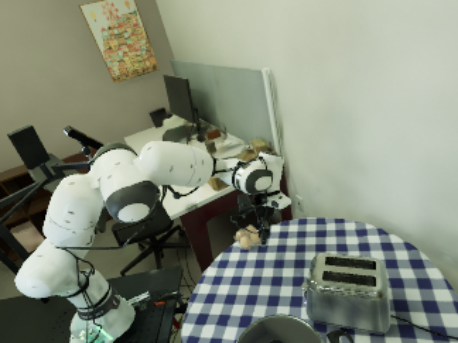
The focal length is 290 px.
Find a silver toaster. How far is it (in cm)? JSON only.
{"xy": [354, 298], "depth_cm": 76.1}
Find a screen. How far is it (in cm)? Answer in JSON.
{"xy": [183, 106], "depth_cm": 244.1}
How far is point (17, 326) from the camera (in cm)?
116.2
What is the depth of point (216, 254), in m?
2.377
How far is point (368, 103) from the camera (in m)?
1.077
